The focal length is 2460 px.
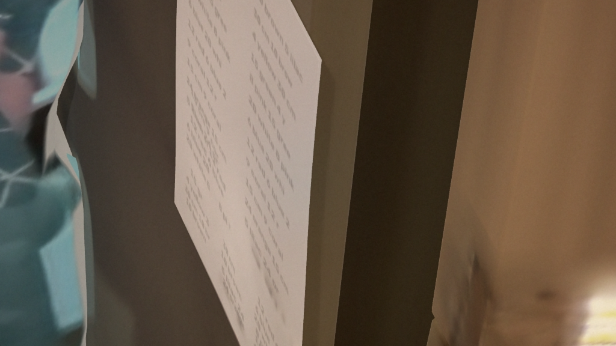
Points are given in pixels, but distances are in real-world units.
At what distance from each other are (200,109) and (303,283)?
162mm

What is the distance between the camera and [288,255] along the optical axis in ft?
3.946

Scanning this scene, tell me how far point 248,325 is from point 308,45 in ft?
0.832

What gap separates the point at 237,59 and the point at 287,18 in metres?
0.099

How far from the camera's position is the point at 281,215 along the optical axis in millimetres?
1200

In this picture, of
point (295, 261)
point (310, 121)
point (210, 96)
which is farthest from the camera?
point (210, 96)

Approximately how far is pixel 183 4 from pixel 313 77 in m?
0.215

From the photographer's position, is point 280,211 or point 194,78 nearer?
point 280,211

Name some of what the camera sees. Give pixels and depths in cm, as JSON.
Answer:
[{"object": "paper sheet", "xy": [253, 235], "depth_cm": 126.2}]

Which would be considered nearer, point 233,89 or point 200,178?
point 233,89

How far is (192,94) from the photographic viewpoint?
132.2 centimetres

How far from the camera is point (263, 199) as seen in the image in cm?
122.6

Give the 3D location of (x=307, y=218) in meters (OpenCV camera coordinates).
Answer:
(0.000, 0.021, 1.159)

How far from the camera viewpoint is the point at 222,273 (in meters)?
1.344

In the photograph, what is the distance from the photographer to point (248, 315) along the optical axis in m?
1.307

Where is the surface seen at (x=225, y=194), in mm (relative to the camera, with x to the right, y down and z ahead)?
(-43, 11, 1301)

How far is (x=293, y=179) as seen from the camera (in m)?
1.165

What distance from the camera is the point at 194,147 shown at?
52.95 inches
